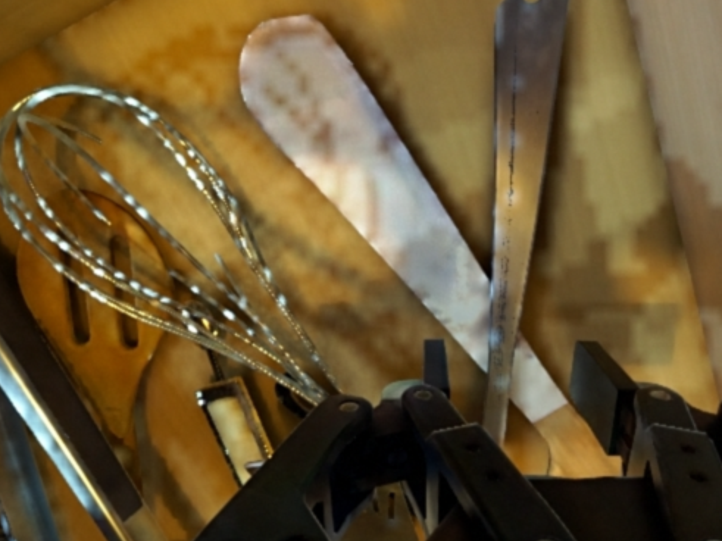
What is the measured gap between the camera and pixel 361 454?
11.1 cm

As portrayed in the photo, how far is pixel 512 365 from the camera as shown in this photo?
187mm

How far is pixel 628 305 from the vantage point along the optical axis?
183mm

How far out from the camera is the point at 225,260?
0.648 ft

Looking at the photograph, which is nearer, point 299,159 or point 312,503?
point 312,503

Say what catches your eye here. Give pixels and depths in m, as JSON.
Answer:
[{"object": "metal utensil", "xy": [528, 119], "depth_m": 0.168}, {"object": "spatula", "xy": [319, 113], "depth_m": 0.176}, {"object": "steel whisk", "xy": [77, 88], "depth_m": 0.155}]

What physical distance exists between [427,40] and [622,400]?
0.13 m

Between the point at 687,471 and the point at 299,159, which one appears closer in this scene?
the point at 687,471

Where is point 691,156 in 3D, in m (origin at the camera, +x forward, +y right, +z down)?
(0.149, 0.108, -0.037)

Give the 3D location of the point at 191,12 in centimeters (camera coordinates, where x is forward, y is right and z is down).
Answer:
(17.7, -5.4, -8.4)

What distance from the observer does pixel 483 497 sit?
0.242 ft

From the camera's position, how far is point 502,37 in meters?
0.17

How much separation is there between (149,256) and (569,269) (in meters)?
0.16

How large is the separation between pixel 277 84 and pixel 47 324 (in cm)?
12.8

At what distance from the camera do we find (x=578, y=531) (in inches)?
2.88

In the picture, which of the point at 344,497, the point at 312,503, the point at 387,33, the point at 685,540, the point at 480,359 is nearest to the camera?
the point at 685,540

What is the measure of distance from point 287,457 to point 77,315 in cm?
15.4

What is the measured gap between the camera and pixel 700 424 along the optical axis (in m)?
0.11
